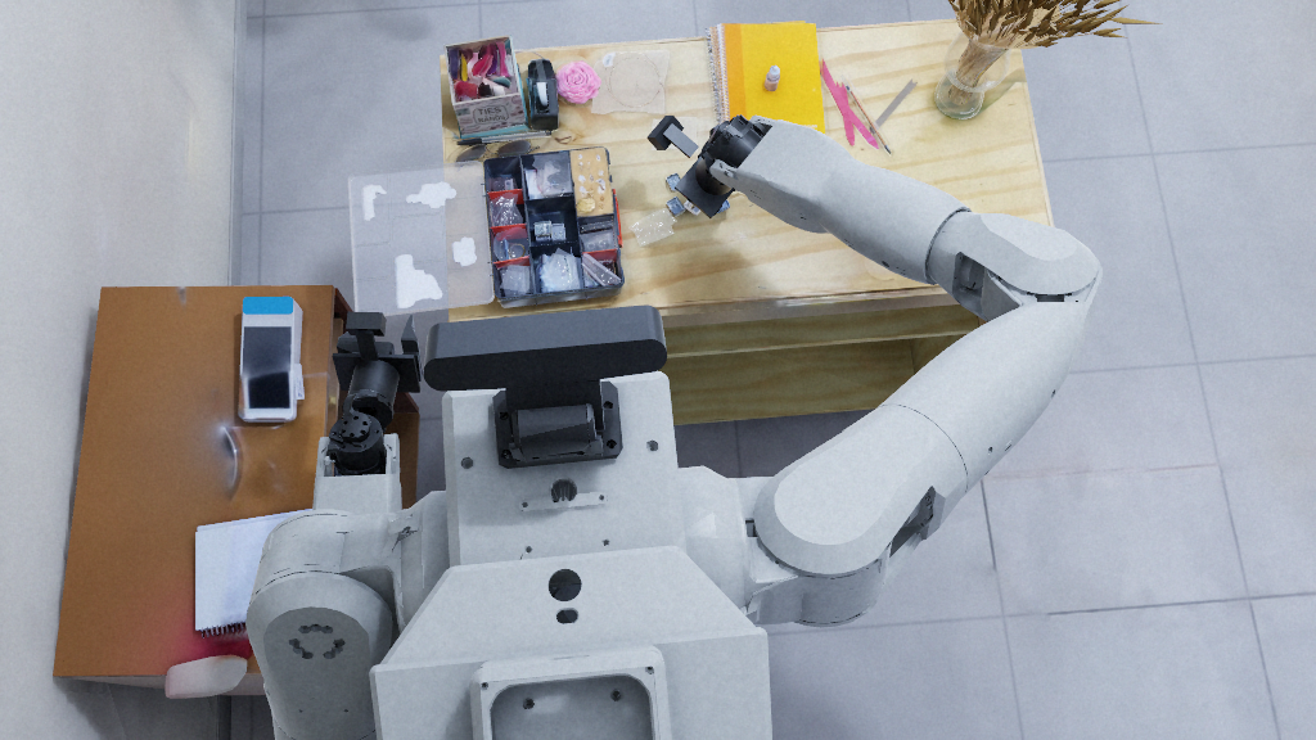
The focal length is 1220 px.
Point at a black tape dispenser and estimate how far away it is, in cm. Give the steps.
Position in the image: (545, 114)
Opposite edges: (539, 59), (546, 130)
Span in pixels = √((546 − 539)² + (130 − 59)²) = 71 px
Real span ≈ 10.6 cm
Distance = focal length × real span / span in pixels = 1220 × 10.6 / 71 = 182.1 cm
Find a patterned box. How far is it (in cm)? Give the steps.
Position in the image: (489, 116)
Opposite edges: (478, 40), (493, 133)
Span in pixels = √((493 − 478)² + (133 − 40)²) = 94 px
Real span ≈ 13.7 cm
Distance = focal length × real span / span in pixels = 1220 × 13.7 / 94 = 177.8 cm
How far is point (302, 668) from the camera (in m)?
1.027
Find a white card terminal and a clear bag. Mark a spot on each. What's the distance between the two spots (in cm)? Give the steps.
White card terminal: at (265, 342), depth ≈ 184.0 cm
Clear bag: at (645, 93), depth ≈ 184.5 cm
Gap across the image ≈ 68.8 cm
Depth gap = 184.5 − 184.0 = 0.5 cm
Straight-line distance = √(gap across the image² + depth gap²) = √(68.8² + 0.5²) = 68.8 cm
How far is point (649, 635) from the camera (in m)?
0.847
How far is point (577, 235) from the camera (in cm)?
177.8
